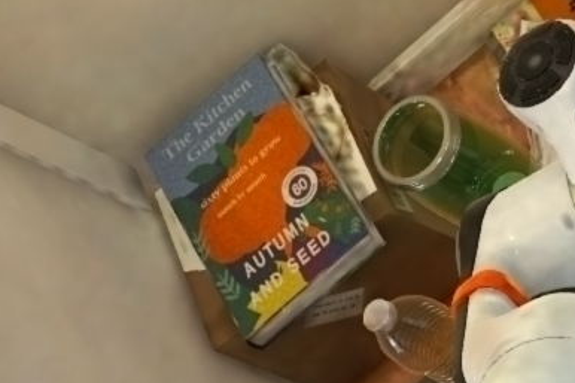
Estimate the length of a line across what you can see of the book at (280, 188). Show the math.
Real size ≈ 15.4 cm
Edge pixels: (192, 243), (332, 157)
Size in pixels = √((332 − 192)² + (243 − 157)²) = 164 px
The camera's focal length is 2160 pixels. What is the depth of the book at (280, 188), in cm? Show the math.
Depth = focal length × real size ÷ size in pixels = 2160 × 15.4 ÷ 164 = 202.8 cm
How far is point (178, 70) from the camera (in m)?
2.057
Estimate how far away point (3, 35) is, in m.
1.934
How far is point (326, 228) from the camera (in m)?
1.938
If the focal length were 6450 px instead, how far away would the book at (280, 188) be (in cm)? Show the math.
Depth = focal length × real size ÷ size in pixels = 6450 × 15.4 ÷ 164 = 605.7 cm
